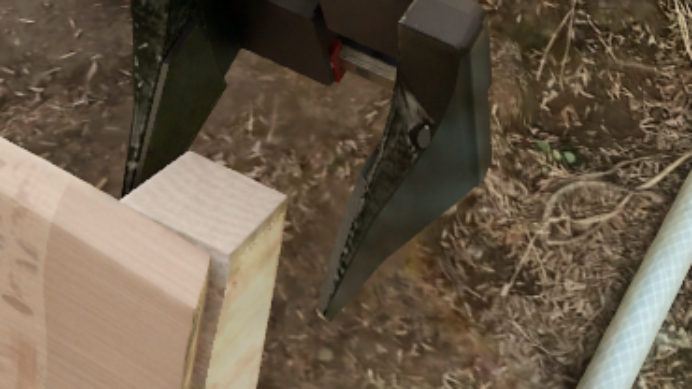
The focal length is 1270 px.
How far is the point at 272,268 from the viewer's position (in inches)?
18.32

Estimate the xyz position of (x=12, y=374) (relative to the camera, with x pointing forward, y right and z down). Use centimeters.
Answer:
(49.4, -12.3, 6.7)

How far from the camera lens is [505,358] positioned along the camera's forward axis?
0.64m

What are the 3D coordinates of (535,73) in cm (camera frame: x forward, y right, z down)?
(75.8, 11.4, -7.3)

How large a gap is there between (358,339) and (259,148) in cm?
12.4

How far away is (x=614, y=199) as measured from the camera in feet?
2.34

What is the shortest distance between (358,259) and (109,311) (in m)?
0.08

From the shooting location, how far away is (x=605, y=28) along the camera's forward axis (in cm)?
78.0

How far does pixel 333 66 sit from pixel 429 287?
0.21 m

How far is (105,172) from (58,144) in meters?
0.03

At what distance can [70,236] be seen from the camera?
42.7 cm

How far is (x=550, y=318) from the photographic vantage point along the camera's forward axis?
26.04 inches

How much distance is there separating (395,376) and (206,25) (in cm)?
22.9

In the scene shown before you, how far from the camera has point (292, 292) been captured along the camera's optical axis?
636mm

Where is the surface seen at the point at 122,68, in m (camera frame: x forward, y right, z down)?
(0.725, -0.123, -0.070)

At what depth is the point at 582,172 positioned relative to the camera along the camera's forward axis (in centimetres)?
72.1

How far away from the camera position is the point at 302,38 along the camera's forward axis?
459mm

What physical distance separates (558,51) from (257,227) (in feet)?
1.26
